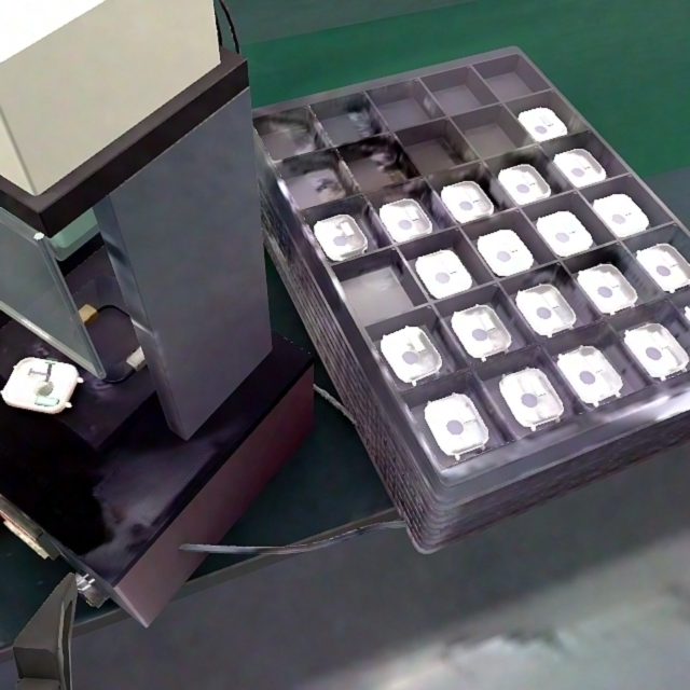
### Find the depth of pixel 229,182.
39.7 cm or so.

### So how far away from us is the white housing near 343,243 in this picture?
Depth: 65.9 cm.

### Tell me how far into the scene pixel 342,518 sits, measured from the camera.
Looks like 61.7 cm.

